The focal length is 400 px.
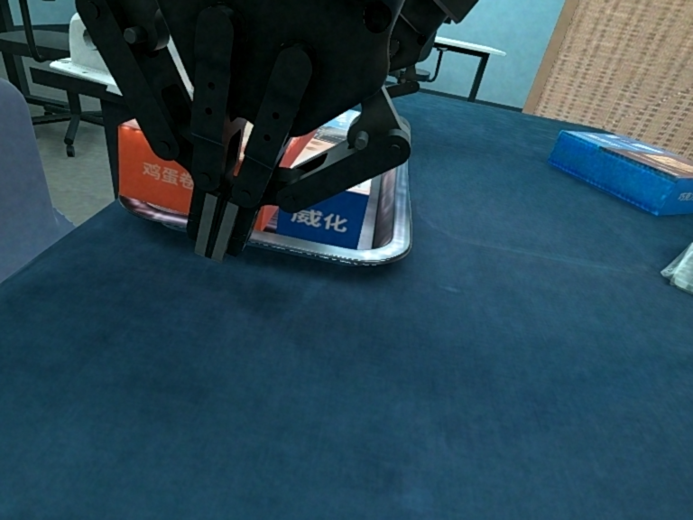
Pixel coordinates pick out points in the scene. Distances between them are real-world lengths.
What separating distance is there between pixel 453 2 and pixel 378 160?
26.4cm

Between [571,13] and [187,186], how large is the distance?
45.92 inches

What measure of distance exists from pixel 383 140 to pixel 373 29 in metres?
0.04

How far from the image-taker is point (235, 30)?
0.415 feet

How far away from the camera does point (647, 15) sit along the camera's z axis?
934 mm

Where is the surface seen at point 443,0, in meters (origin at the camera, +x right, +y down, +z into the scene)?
(0.080, -0.215, 0.332)

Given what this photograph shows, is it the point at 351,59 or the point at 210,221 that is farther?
the point at 210,221

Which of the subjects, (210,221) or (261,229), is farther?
(261,229)

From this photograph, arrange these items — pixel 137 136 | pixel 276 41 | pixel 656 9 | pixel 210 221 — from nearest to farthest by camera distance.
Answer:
pixel 276 41 < pixel 210 221 < pixel 137 136 < pixel 656 9

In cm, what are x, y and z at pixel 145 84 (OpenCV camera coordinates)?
(-7.3, -6.4, 14.6)

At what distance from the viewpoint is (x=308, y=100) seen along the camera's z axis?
143 mm

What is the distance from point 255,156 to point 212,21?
0.147 ft

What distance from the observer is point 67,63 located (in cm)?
48.5

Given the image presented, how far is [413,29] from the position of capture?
39.7 cm

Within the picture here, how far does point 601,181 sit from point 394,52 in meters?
0.30

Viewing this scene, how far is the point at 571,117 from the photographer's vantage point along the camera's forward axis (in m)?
1.09

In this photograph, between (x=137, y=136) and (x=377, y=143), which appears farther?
(x=137, y=136)

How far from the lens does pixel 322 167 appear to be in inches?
6.21

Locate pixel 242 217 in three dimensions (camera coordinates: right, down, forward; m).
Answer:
(-0.047, -0.019, 0.180)

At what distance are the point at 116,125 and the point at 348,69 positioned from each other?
45.9 centimetres

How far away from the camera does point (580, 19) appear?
100.3 cm

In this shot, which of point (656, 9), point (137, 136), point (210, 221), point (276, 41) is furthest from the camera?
point (656, 9)

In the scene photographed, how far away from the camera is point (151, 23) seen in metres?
0.14
